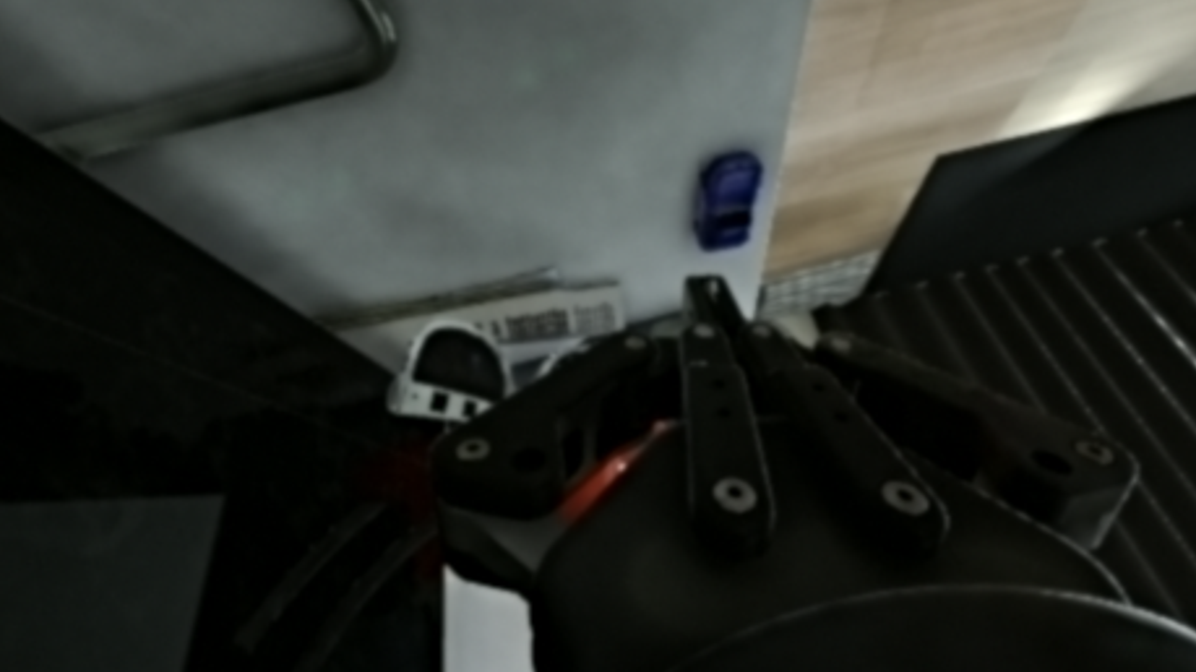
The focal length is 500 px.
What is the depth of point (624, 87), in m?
0.212
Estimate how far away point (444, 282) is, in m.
0.302
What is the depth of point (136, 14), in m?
0.155
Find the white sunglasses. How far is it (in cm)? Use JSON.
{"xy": [431, 373], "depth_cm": 20.0}
